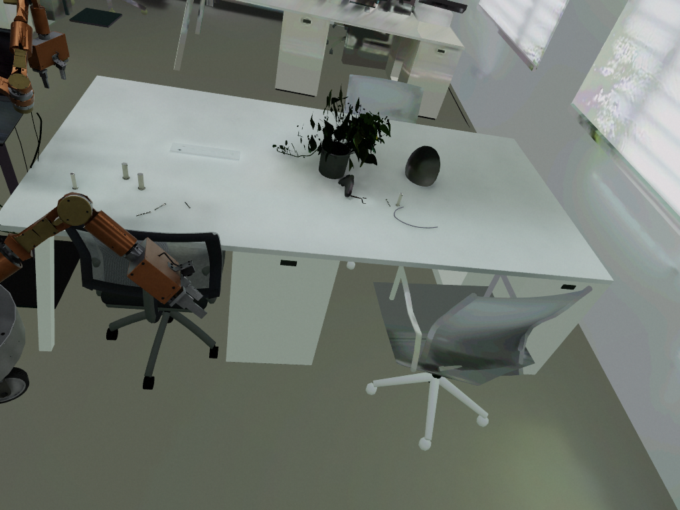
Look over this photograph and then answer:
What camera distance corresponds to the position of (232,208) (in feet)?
5.858

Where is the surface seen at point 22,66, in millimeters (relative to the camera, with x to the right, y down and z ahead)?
(-995, -590, 1447)

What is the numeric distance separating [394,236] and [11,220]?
133.7 cm

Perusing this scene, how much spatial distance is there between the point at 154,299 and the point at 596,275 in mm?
1765

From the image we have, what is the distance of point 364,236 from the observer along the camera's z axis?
71.71 inches

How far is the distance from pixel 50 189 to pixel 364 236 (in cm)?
115.5

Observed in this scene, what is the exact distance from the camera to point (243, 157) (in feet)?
6.791

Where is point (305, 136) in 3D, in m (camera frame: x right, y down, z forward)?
(-0.175, -0.596, 2.325)

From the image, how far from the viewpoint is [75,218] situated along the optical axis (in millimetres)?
742

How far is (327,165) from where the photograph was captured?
2.032 metres

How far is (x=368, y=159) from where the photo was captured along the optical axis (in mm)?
2000

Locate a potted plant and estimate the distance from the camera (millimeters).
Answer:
(329, 150), 1920 millimeters

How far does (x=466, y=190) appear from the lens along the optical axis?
7.377 ft

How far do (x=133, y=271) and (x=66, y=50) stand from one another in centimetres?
136.2

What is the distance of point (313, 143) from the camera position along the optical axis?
6.701 ft

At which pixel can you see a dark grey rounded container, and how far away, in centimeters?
[425,167], 212.8 centimeters

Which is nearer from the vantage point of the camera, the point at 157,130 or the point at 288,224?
the point at 288,224

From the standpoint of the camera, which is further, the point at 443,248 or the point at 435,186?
the point at 435,186

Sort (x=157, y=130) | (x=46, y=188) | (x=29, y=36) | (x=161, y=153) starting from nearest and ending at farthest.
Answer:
(x=29, y=36)
(x=46, y=188)
(x=161, y=153)
(x=157, y=130)
